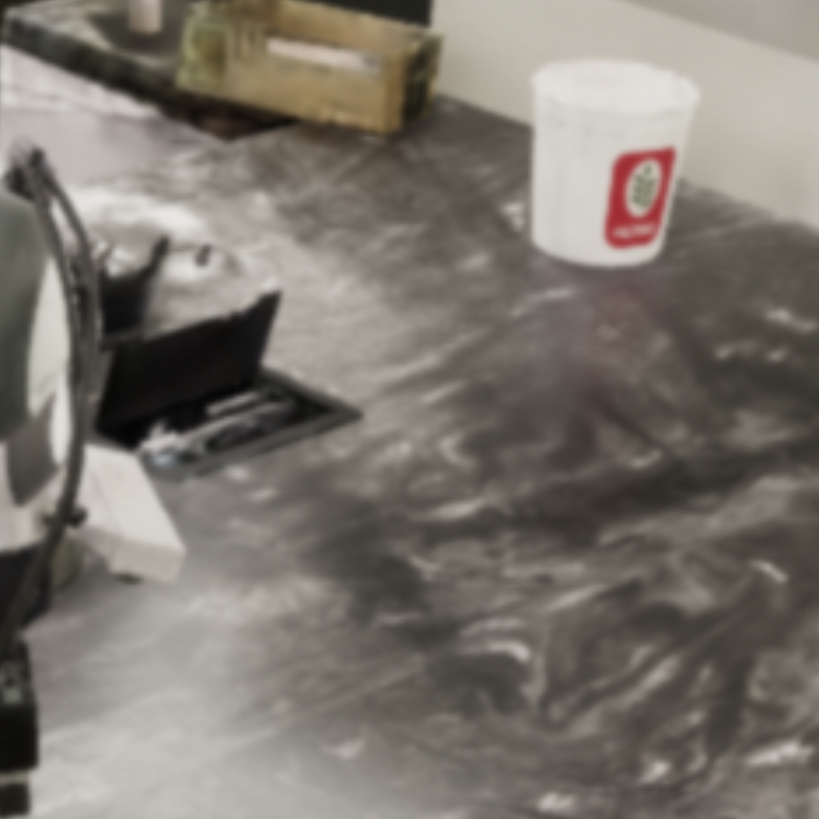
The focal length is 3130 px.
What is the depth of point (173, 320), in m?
2.854
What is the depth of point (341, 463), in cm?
259.8
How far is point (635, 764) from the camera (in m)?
2.189
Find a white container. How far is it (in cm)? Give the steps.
Position in the image: (582, 190)
Endpoints: (532, 162), (678, 162)
Span in pixels = 678 - 532 = 146 px
Real span ≈ 13.8 cm
Depth = focal length × real span / span in pixels = 3130 × 13.8 / 146 = 295.8 cm
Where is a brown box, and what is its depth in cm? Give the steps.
Position in the image: (320, 71)
Endpoints: (182, 34), (433, 89)
Span in pixels = √((433 - 182)² + (89 - 34)²) = 257 px
Real span ≈ 27.9 cm
Depth = focal length × real span / span in pixels = 3130 × 27.9 / 257 = 339.8 cm
